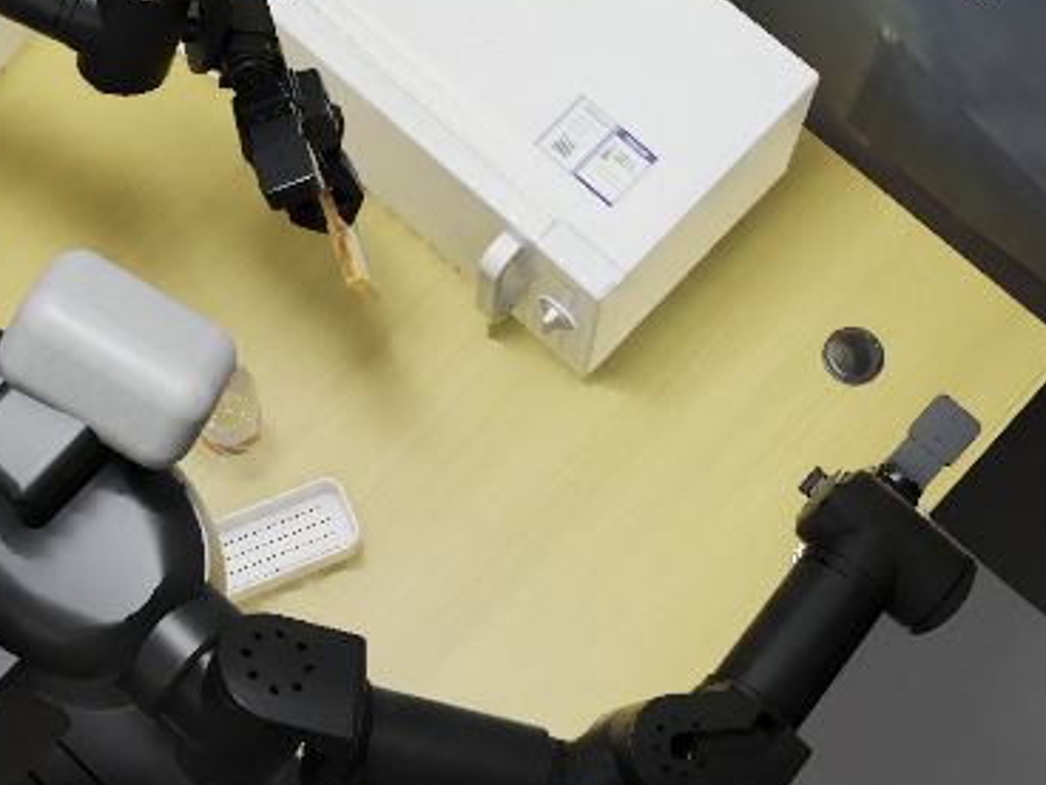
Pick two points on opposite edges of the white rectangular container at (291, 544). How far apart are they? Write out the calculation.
True size ≈ 7.8 cm
Edges: (269, 501), (299, 576)
Size in pixels = sqrt((299 - 269)^2 + (576 - 501)^2) = 81 px
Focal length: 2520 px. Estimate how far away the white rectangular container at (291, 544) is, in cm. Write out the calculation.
Distance = focal length * true size / size in pixels = 2520 * 7.8 / 81 = 242.7 cm
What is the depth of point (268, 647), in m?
1.776
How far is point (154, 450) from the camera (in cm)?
175.3
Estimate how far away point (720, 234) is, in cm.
248.4
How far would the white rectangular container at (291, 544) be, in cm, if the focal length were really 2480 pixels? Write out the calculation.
Distance = focal length * true size / size in pixels = 2480 * 7.8 / 81 = 238.8 cm
